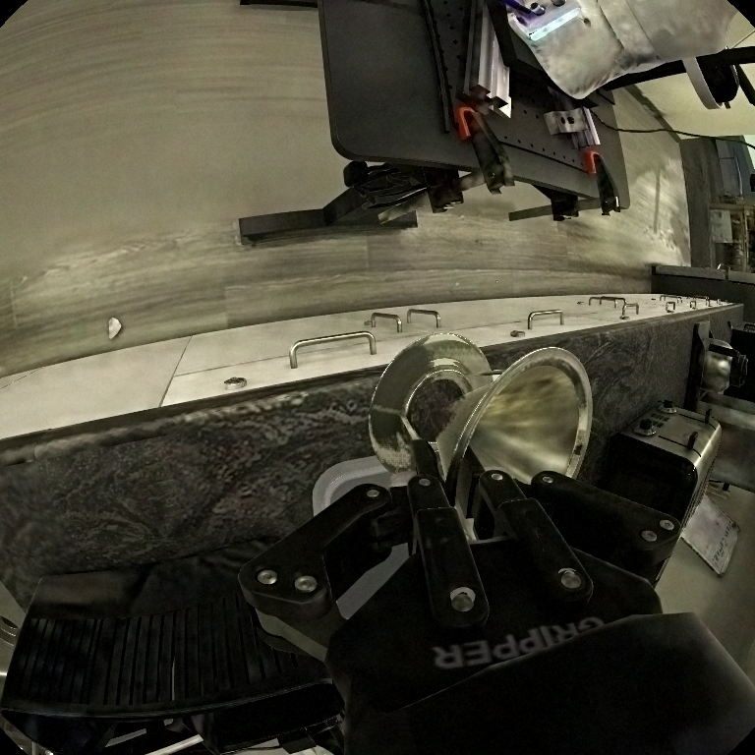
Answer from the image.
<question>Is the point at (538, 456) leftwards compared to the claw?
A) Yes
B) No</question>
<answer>B) No</answer>
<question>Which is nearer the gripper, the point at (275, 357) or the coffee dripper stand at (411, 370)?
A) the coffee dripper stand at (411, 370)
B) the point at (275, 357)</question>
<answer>A) the coffee dripper stand at (411, 370)</answer>
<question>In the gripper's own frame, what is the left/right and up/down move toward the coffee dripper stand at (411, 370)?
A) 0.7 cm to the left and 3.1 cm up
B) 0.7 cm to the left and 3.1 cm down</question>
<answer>A) 0.7 cm to the left and 3.1 cm up</answer>
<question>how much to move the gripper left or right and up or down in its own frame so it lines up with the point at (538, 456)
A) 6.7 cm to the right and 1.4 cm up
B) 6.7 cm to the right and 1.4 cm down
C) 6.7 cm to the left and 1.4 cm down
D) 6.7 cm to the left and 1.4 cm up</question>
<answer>B) 6.7 cm to the right and 1.4 cm down</answer>
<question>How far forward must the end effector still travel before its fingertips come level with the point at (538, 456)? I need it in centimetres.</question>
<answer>2.1 cm</answer>
